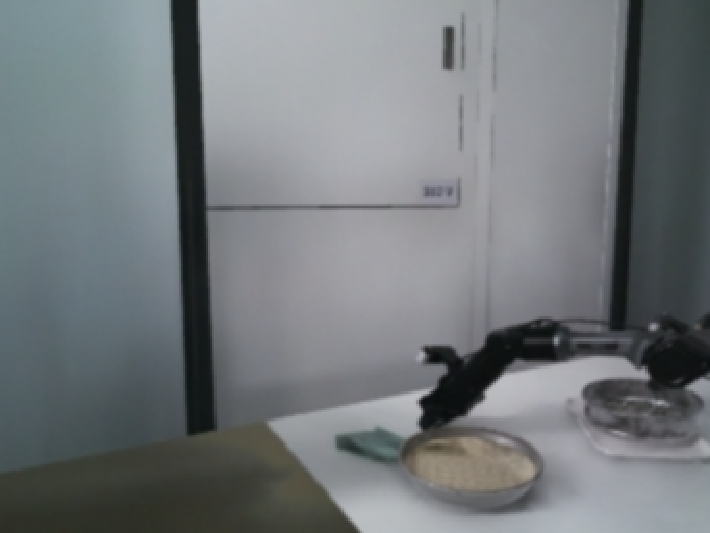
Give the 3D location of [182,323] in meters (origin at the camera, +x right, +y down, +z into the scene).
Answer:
(-0.407, 0.136, 1.424)

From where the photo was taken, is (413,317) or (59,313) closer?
(59,313)

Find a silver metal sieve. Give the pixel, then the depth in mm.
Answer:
[644, 425], 956 mm

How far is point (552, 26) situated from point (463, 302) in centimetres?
95.5

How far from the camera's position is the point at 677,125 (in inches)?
87.59

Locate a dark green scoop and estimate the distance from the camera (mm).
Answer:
[390,444], 984 mm

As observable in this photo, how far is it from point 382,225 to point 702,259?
5.330 feet

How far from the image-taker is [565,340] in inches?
33.94

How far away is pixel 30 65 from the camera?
1.22 m

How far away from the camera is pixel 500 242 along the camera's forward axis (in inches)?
73.31

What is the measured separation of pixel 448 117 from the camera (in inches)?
67.22

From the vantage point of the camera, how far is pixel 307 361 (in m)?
1.59

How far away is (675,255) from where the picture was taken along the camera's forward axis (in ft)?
7.61

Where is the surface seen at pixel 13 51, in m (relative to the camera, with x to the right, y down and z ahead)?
(-0.673, -0.428, 1.205)

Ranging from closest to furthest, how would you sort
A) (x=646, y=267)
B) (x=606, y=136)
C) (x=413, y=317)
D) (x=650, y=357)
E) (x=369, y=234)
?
1. (x=650, y=357)
2. (x=369, y=234)
3. (x=413, y=317)
4. (x=606, y=136)
5. (x=646, y=267)

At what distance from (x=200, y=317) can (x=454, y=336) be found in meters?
0.79

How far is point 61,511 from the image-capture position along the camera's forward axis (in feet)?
2.70

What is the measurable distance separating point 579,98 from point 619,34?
0.31m

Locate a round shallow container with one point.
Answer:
(477,479)

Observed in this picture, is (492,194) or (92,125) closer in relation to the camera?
(92,125)

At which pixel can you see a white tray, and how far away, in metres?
(669,450), 0.943 metres
